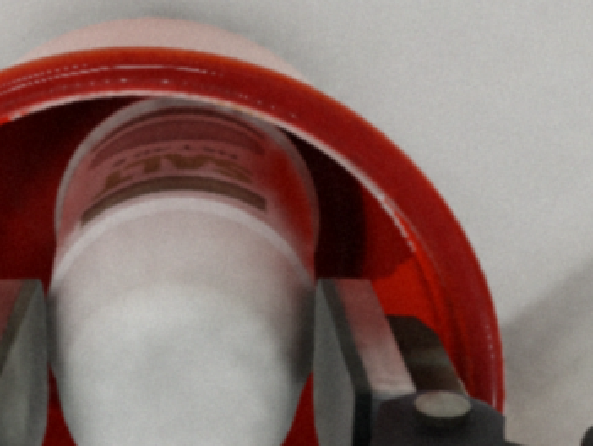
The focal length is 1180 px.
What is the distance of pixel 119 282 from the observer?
0.457 ft

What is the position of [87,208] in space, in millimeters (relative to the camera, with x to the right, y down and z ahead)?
(-29, -2, 165)

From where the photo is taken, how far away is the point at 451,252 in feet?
0.467

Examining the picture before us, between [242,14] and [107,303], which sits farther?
[242,14]

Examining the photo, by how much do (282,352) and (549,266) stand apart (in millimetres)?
105

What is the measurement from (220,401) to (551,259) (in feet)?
0.363

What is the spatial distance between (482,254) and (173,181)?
3.44 inches

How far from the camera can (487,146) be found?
0.223 metres

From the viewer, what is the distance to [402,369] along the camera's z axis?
0.129m

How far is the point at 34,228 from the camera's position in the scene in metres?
0.218

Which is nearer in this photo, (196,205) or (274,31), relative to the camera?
(196,205)

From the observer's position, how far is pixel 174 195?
15.4 cm

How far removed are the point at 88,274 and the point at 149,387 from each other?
0.018 metres

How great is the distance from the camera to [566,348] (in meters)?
0.232

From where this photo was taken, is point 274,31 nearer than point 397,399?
No

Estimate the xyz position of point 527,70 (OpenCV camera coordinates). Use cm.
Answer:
(4.2, -2.8, 22.0)

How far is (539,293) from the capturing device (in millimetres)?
233
